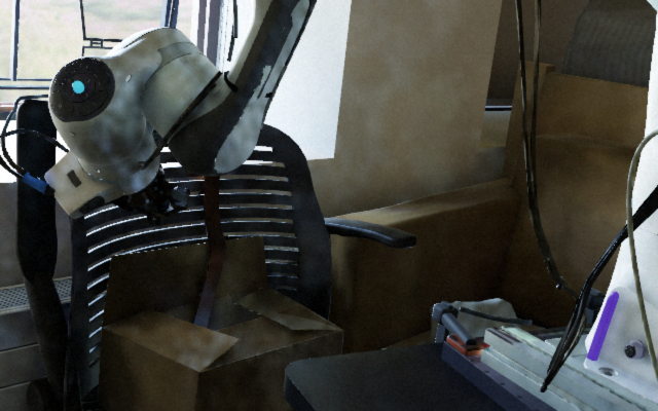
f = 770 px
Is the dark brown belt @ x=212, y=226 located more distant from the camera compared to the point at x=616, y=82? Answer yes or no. no
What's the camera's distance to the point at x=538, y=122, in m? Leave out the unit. 2.03
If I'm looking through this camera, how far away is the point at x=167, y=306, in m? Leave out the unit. 1.23
